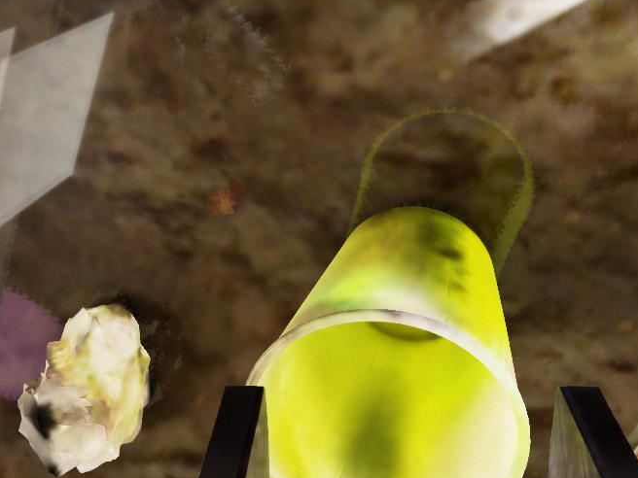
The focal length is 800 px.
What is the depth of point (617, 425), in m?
0.124
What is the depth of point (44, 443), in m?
0.304
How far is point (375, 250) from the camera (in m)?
0.247
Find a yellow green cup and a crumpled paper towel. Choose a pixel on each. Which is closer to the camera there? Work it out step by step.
Yellow green cup: pixel (407, 412), depth ~ 27.5 cm
Crumpled paper towel: pixel (86, 376), depth ~ 30.8 cm
Compare the depths: 27.5 < 30.8
Closer: yellow green cup
